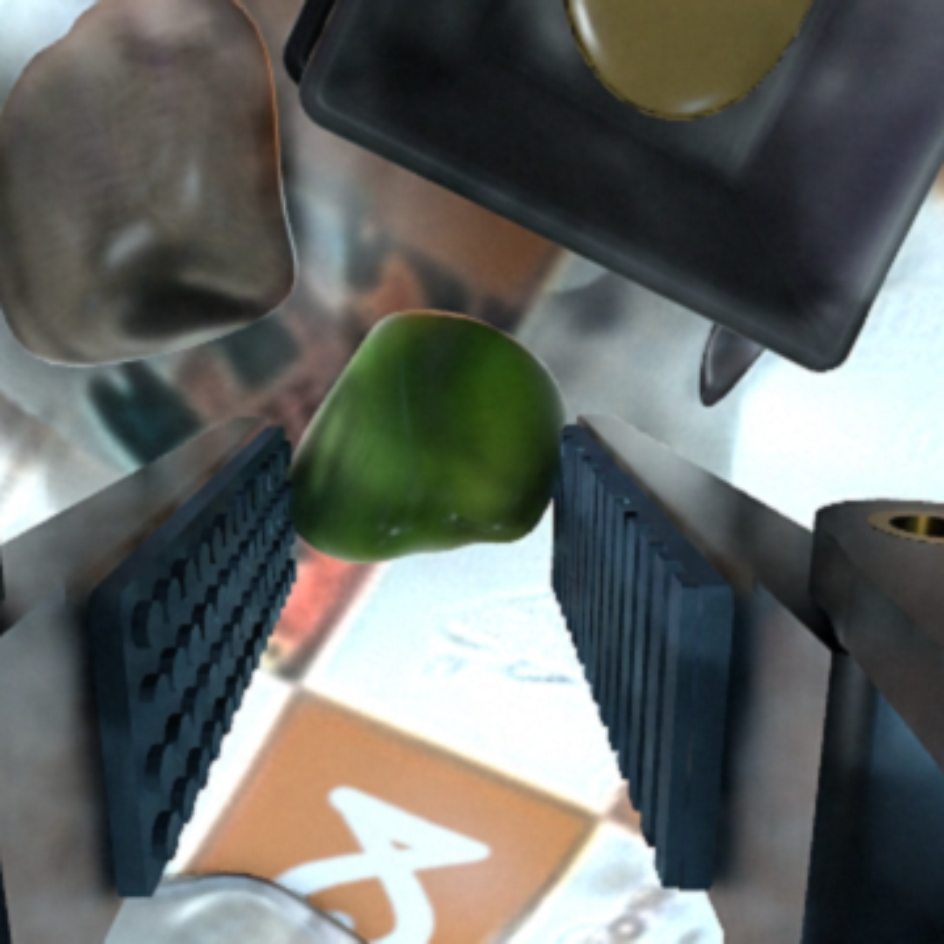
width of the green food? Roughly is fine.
0.03 m
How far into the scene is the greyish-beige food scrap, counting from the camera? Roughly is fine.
0.11 m
